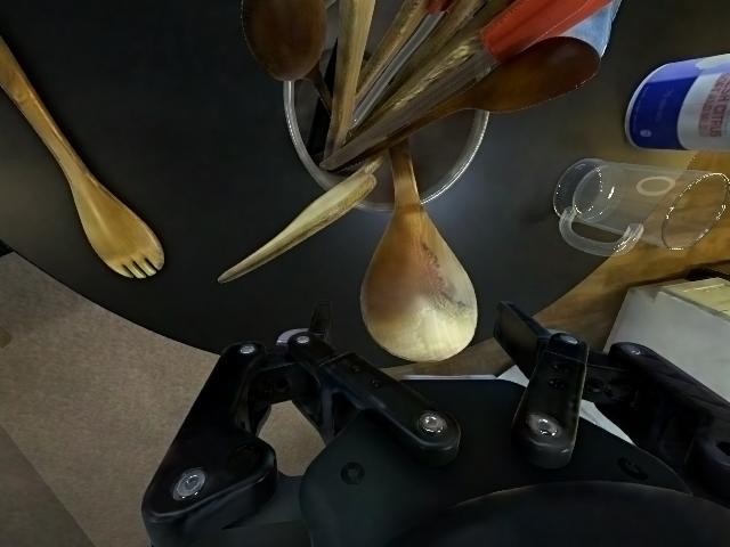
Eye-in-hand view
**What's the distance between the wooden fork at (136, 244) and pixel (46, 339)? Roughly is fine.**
1.19 m

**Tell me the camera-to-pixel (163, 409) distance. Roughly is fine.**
It's roughly 1.32 m from the lens.

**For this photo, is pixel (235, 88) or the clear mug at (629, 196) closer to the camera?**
It looks like pixel (235, 88) is nearer.

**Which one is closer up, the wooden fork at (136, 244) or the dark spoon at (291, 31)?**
I'd say the dark spoon.

